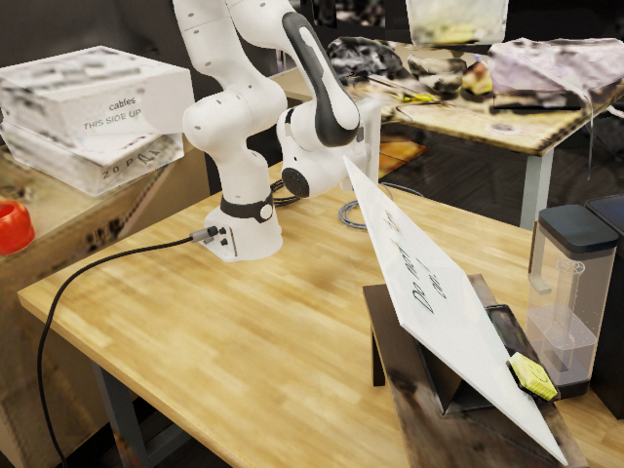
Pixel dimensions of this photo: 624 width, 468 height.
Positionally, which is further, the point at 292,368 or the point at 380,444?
the point at 292,368

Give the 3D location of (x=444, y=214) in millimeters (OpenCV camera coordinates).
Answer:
(335, -48, 1663)

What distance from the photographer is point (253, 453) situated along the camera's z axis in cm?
104.3

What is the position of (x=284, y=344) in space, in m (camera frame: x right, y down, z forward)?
(-0.054, 0.214, 1.268)

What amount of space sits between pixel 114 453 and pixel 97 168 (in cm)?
90.3

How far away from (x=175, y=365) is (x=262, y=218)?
418 millimetres

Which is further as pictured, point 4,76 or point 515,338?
point 4,76

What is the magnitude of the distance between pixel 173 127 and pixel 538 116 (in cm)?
107.8

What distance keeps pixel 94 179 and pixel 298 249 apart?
0.58 m

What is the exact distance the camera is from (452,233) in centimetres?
158.2

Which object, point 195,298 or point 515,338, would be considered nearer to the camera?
point 515,338

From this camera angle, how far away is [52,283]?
1.51 m

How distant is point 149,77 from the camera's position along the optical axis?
5.796 feet

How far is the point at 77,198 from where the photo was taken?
5.575 feet

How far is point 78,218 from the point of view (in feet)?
5.38

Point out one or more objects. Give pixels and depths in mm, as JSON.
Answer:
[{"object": "clear water tank", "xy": [560, 343], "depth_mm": 1035}, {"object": "white box", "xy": [148, 97], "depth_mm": 1796}, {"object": "white board", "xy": [437, 317], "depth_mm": 727}, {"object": "grey cable coil", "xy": [351, 204], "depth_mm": 1717}]

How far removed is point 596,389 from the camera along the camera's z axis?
109.6 cm

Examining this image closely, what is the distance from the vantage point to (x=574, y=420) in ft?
3.47
